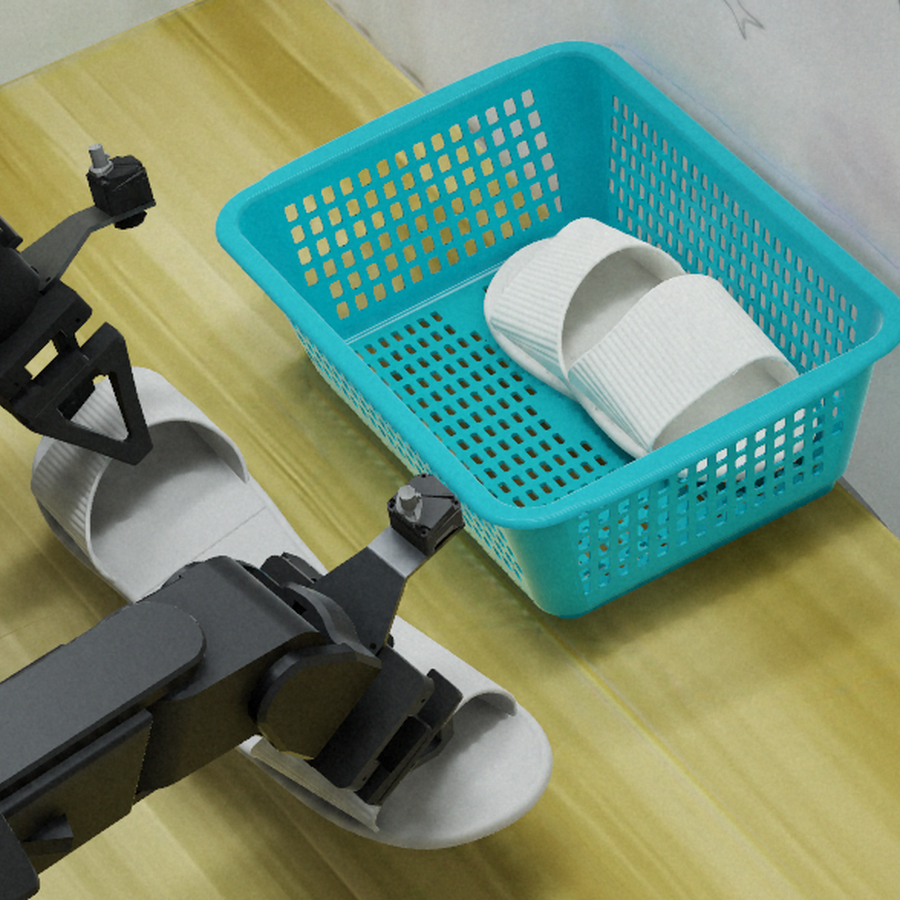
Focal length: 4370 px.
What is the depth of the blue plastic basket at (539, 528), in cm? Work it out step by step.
True span: about 24.4 cm
Edges: (404, 463), (733, 153)
Span in pixels = sqrt((733 - 404)^2 + (463 - 153)^2) = 452 px
Distance from the camera = focal length * true span / span in pixels = 4370 * 24.4 / 452 = 235.9 cm
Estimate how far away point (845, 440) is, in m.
2.27
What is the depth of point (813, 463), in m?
2.27
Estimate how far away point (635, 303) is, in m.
2.31
